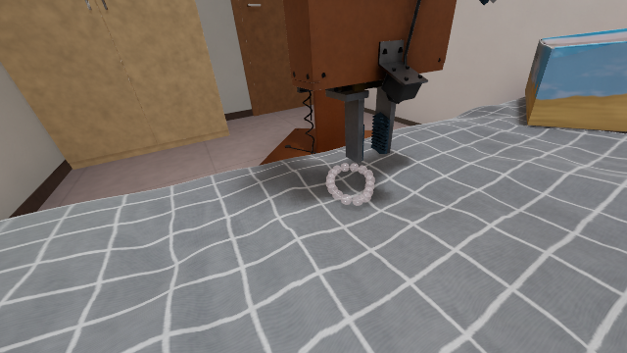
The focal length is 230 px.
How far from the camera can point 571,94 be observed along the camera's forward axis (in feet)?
1.16

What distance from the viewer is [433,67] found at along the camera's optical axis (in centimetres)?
23.7

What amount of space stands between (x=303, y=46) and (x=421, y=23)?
11.5 cm

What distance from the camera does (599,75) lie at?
13.01 inches

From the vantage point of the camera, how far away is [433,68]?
0.24 m

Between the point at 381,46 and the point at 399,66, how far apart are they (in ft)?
0.08

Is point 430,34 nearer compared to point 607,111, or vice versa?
point 430,34

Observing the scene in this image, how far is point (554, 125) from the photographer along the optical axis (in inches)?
15.01

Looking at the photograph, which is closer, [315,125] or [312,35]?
[312,35]

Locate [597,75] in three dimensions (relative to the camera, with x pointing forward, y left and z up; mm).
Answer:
(331, -406, 145)

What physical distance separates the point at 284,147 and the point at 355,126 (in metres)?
0.84

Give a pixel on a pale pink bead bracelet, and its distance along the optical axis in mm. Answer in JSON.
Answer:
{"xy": [367, 193], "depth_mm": 242}

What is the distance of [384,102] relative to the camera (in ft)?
0.83

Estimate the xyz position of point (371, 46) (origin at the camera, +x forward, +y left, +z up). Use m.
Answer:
(0.194, -0.049, 0.109)

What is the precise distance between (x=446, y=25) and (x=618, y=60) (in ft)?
0.99

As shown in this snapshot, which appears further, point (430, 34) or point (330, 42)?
point (430, 34)

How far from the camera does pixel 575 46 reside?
0.33 m

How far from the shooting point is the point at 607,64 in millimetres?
322
